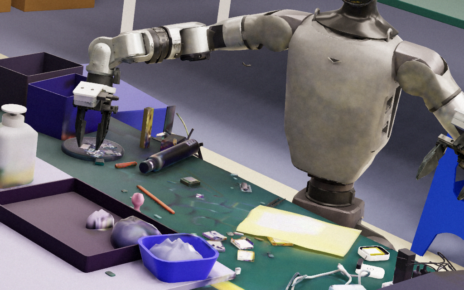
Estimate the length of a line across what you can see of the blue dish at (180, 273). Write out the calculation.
Physical span: about 11.9 cm
Edge pixels: (142, 260), (218, 254)
Span in the image = sqrt((218 - 142)^2 + (260 - 254)^2) = 76 px
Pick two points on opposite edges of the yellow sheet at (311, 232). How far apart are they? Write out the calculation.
Physical span: about 19.4 cm
Edge pixels: (246, 217), (353, 243)
Span in the image = sqrt((353 - 246)^2 + (243 - 217)^2) = 110 px
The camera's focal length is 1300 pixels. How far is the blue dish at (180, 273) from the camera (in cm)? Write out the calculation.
Depth = focal length * physical span / span in the image = 1300 * 11.9 / 76 = 203.6 cm
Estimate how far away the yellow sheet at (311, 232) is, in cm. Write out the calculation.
Depth = focal length * physical span / span in the image = 1300 * 19.4 / 110 = 229.3 cm
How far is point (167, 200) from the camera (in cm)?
234.9
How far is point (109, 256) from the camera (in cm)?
200.4
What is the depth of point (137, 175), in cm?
245.3
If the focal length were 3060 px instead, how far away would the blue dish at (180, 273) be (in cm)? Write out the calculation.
Depth = focal length * physical span / span in the image = 3060 * 11.9 / 76 = 479.1 cm
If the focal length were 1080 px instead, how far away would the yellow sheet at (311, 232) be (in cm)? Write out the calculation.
Depth = focal length * physical span / span in the image = 1080 * 19.4 / 110 = 190.5 cm
